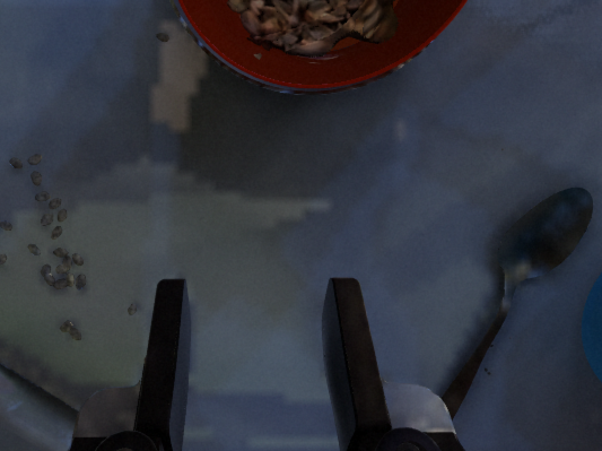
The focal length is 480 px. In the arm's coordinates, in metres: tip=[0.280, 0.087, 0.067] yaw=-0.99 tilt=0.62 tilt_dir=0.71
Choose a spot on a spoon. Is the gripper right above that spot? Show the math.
Spoon: pixel (524, 246)
Where the gripper would land: (272, 223)
Error right in the picture ≈ 0.130 m
Error up in the picture ≈ -0.011 m
Picture right, in the arm's axes = (cos(yaw), sin(yaw)) = (cos(-0.99), sin(-0.99)) = (0.549, -0.836)
Picture up, in the arm's axes = (-sin(yaw), cos(yaw)) = (0.836, 0.549)
Move = error right * picture right + error up * picture up = 0.130 * (0.549, -0.836) + (-0.011) * (0.836, 0.549) = (0.062, -0.115) m
Target = tip + move = (0.280, 0.087) + (0.062, -0.115) = (0.342, -0.028) m
Distance to move = sqrt(0.062^2 + (-0.115)^2) = 0.131 m
Lined up (within 0.02 m)? 0.131 >= 0.02, so no
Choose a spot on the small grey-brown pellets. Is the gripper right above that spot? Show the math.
Small grey-brown pellets: pixel (49, 278)
Where the gripper would land: (272, 223)
Error right in the picture ≈ -0.129 m
Error up in the picture ≈ -0.034 m
Picture right, in the arm's axes = (cos(yaw), sin(yaw)) = (cos(-0.99), sin(-0.99)) = (0.549, -0.836)
Picture up, in the arm's axes = (-sin(yaw), cos(yaw)) = (0.836, 0.549)
Move = error right * picture right + error up * picture up = -0.129 * (0.549, -0.836) + (-0.034) * (0.836, 0.549) = (-0.099, 0.089) m
Target = tip + move = (0.280, 0.087) + (-0.099, 0.089) = (0.181, 0.176) m
Distance to move = sqrt((-0.099)^2 + 0.089^2) = 0.133 m
Lined up (within 0.02 m)? 0.133 >= 0.02, so no
